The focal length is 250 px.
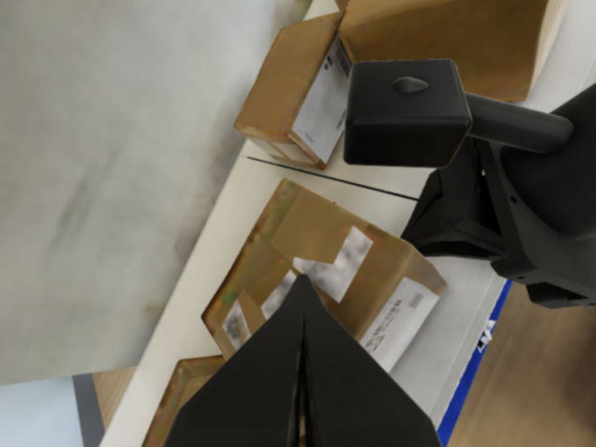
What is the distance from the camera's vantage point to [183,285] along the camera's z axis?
42.6 cm

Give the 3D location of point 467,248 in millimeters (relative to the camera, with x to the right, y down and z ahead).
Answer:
(114, 17, 166)

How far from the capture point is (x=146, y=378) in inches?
16.08

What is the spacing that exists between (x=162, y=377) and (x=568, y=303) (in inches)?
19.03

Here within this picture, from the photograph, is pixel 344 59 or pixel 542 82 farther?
pixel 344 59

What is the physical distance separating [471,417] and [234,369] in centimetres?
73.0

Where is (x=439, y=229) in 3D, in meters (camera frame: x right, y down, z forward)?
(0.076, 0.003, 0.132)

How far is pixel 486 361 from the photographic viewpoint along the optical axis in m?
0.542

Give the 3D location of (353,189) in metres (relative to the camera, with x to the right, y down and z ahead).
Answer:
(0.064, -0.039, 0.286)

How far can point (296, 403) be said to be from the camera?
0.083m

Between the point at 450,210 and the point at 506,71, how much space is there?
0.154 meters

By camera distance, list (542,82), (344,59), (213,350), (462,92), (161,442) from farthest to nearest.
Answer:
(213,350) → (344,59) → (542,82) → (161,442) → (462,92)

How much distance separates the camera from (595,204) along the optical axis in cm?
9.3

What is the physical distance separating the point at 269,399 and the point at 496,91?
287 millimetres

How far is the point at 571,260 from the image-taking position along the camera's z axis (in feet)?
0.331

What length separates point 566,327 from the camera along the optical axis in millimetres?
490

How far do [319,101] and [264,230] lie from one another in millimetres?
193

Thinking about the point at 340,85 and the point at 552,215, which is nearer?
the point at 552,215

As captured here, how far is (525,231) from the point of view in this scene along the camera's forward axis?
98 mm

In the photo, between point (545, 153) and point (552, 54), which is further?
point (552, 54)

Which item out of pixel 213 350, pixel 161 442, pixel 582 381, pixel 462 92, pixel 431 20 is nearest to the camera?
pixel 462 92

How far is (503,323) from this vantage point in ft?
1.786

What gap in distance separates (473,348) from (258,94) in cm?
33.2
